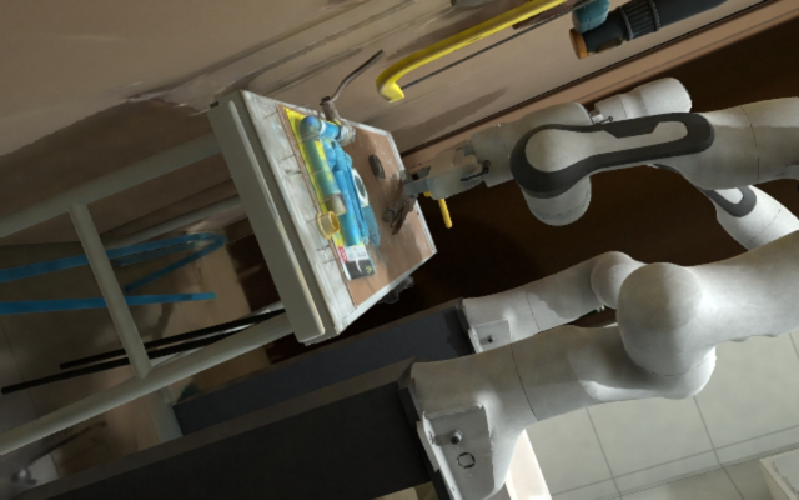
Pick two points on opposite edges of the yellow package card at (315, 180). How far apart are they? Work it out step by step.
Real size ~ 23.0 cm
Edge pixels: (280, 92), (355, 278)
Size in the image = sqrt((355 - 280)**2 + (278 - 92)**2) = 201 px
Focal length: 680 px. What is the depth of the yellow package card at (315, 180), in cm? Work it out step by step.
Depth = focal length * real size / size in the image = 680 * 23.0 / 201 = 77.8 cm
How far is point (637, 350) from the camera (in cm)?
83.3
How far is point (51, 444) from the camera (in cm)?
128.1
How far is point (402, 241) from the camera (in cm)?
121.8
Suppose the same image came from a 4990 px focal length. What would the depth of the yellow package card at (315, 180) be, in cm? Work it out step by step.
Depth = focal length * real size / size in the image = 4990 * 23.0 / 201 = 571.0 cm
